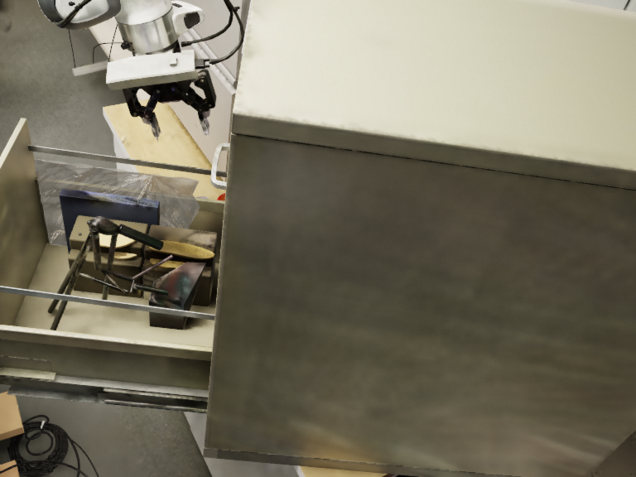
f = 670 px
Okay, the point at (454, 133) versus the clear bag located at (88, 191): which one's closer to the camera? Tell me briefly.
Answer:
That's the point at (454, 133).
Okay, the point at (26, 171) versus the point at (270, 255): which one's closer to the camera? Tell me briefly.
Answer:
That's the point at (270, 255).
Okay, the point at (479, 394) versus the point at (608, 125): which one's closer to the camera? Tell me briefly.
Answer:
That's the point at (608, 125).
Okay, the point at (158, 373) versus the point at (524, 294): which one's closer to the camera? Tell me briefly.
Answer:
That's the point at (524, 294).
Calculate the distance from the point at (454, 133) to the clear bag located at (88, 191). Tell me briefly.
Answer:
My estimate is 75.5 centimetres.
